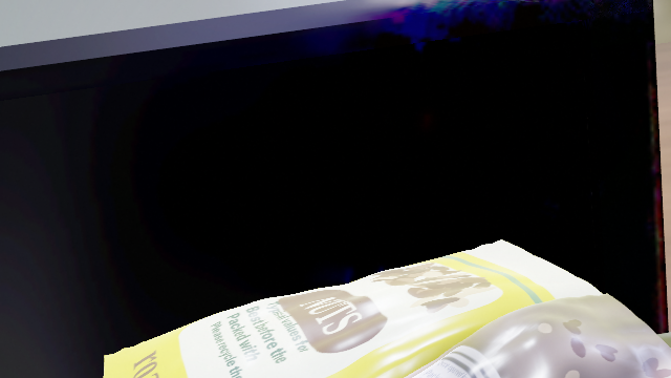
Check whether the distance from the camera to the spot at (180,356) exceeds 32 cm. Format: JSON
Answer:
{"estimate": true}
Determine the distance from the spot at (196,349) to the spot at (338,361). [cm] No need to be exact. Format: JSON
Answer:
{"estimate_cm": 4}
Please compute the straight-line distance between the spot at (299,343) and the spot at (415,275). [cm] No need to be exact. Format: JSON
Answer:
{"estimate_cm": 4}
how far away is the spot at (204,356) from the spot at (489,335)
[cm] No need to be exact. Format: JSON
Answer:
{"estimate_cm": 7}
